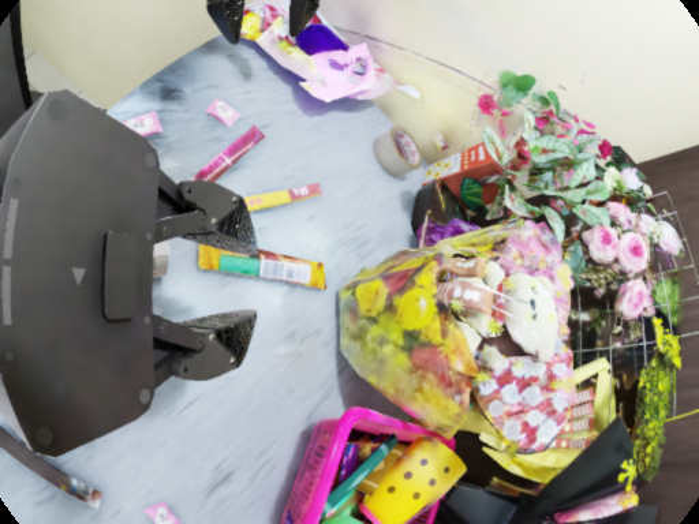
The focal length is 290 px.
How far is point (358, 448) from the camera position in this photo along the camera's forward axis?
30.9 cm

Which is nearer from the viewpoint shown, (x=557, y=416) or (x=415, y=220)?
(x=557, y=416)

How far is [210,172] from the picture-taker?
286 mm

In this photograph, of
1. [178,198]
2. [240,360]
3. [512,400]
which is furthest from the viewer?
[512,400]

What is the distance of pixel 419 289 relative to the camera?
284mm

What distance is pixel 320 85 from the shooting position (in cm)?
39.5

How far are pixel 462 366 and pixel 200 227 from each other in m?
0.255

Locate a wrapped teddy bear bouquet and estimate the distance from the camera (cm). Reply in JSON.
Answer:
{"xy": [516, 326], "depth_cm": 25.3}

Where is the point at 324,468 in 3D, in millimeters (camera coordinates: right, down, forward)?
(-24, 198, 229)

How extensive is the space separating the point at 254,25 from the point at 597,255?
1.994 ft

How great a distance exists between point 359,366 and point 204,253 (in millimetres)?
215

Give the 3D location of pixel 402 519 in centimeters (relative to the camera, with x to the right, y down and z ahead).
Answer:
(6.5, 31.7, 25.5)

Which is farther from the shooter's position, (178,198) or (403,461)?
(403,461)

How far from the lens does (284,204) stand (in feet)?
1.154

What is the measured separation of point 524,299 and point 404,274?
0.131 metres

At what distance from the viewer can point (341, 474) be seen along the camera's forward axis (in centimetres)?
28.7

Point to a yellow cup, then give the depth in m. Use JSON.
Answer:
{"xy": [440, 467], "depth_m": 0.285}

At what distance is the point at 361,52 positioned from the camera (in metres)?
0.434

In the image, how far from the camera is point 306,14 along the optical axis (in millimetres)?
259
